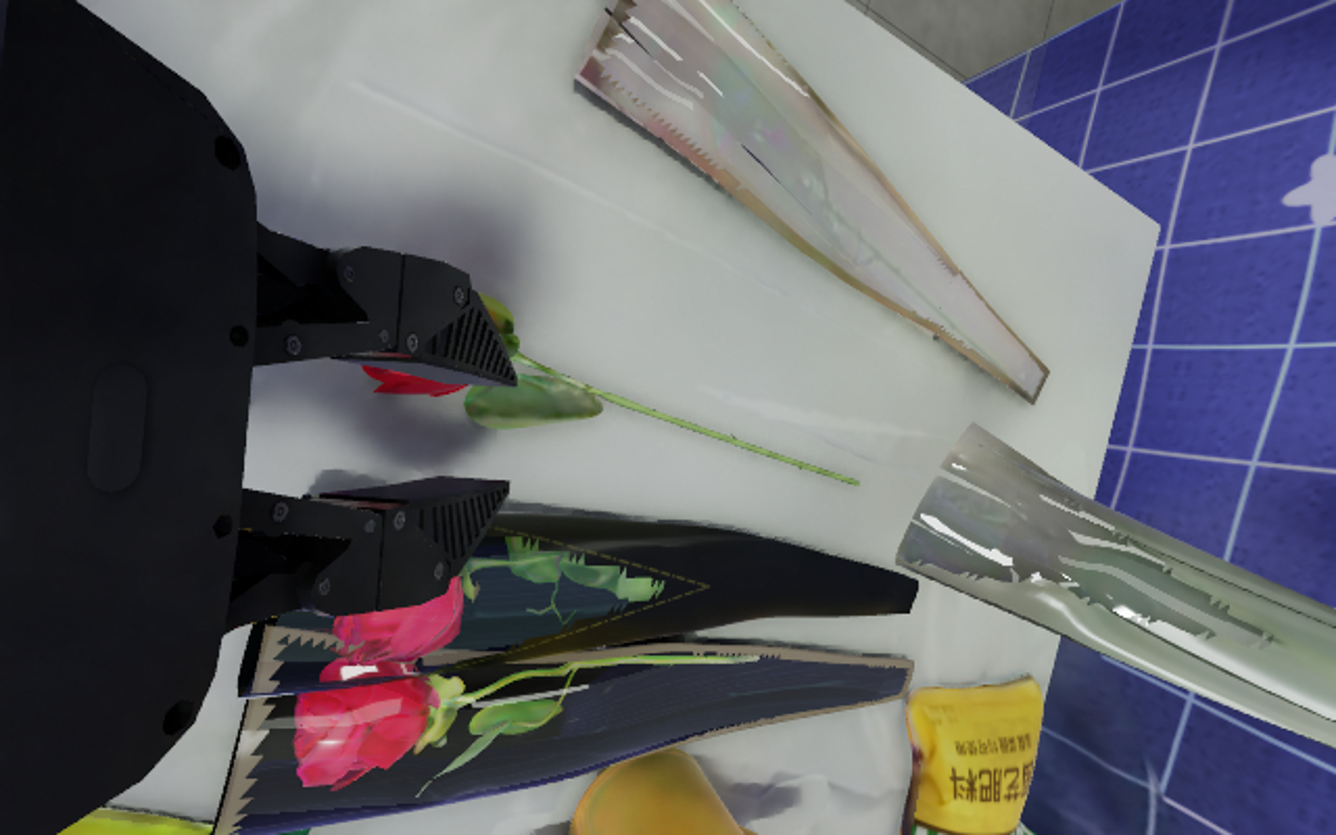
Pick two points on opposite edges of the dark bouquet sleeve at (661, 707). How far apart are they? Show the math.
Actual size ≈ 42.8 cm
Edge pixels: (228, 771), (914, 670)
Apparent size = √((914 - 228)² + (771 - 670)²) = 693 px
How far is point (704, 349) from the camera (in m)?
0.351
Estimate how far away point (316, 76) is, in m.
0.256
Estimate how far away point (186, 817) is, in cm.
26.4
